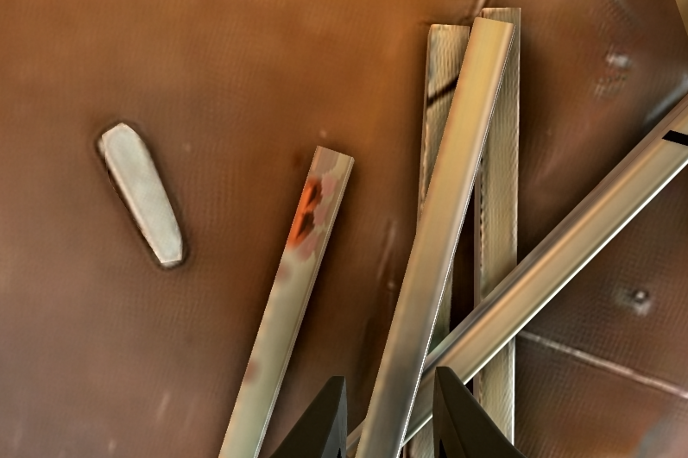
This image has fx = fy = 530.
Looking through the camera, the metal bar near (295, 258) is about 16.9 cm away.
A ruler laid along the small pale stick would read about 4.7 cm.
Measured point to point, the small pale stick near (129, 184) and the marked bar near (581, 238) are 14.6 cm apart.
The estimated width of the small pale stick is 1.5 cm.
